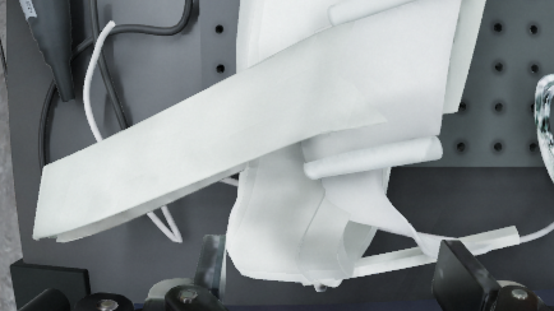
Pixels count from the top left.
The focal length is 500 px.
**After a 5.2 centimeters push forward along its pointing axis, is the end effector still shy of point [443, 36]? True or false?**
false

**Does pointing the jaws straight at point [443, 36] require an upward or a downward shift in the gripper camera image?**
up

**Which direction, left or right, aligns the end effector with point [443, 36]?**
right

